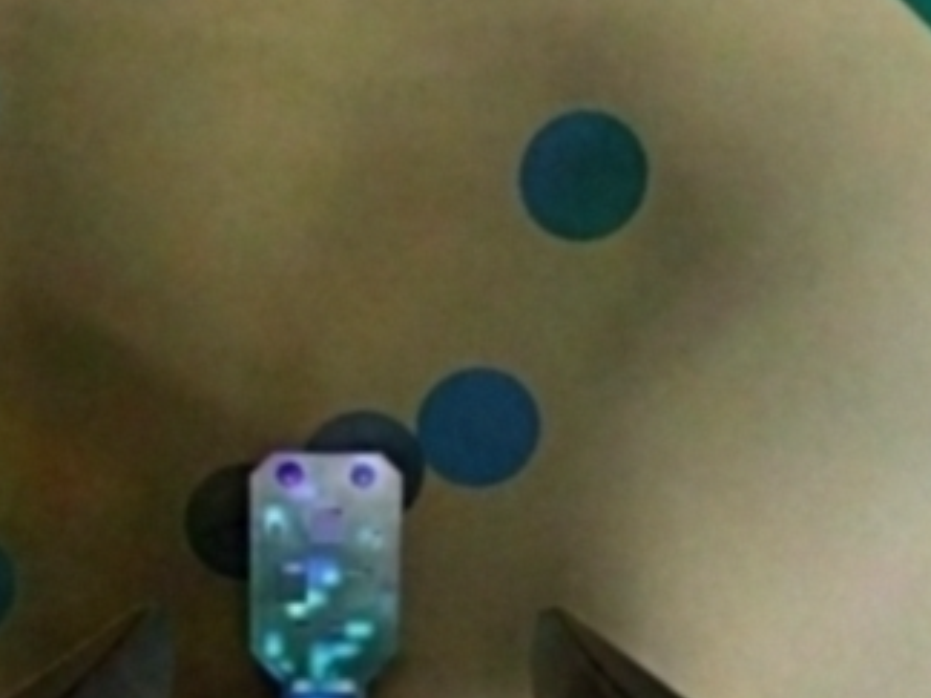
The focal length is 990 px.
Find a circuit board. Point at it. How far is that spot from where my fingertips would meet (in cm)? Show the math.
Where the fingertips would meet: pixel (351, 631), depth ≈ 11.4 cm
Circuit board: pixel (354, 570), depth ≈ 13.7 cm
Forward = object depth − fingertip depth = 13.7 − 11.4 = 2.3 cm
Right of the fingertips ≈ 0.0 cm
Down from the fingertips ≈ -0.1 cm
Straight-line distance = √(forward² + right² + down²) = √(2.3² + 0.0² + (-0.1)²) = 2.3 cm
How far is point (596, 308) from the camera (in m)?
0.13
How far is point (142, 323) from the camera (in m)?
0.13
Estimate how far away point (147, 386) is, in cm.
13.2
